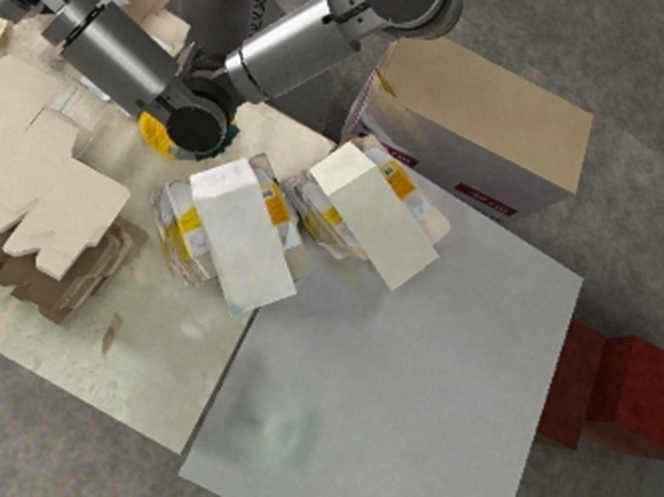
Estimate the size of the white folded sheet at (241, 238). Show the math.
True span ≈ 25.0 cm
Opposite edges: (217, 166), (263, 304)
Span in the image = √((263 − 217)² + (304 − 166)²) = 145 px
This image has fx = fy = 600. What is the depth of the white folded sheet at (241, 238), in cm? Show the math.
Distance = focal length × true span ÷ span in the image = 600 × 25.0 ÷ 145 = 103.4 cm
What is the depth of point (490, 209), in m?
1.429
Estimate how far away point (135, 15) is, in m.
1.171
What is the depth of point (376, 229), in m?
1.087
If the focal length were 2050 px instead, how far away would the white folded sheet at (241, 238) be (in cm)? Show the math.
Distance = focal length × true span ÷ span in the image = 2050 × 25.0 ÷ 145 = 353.4 cm
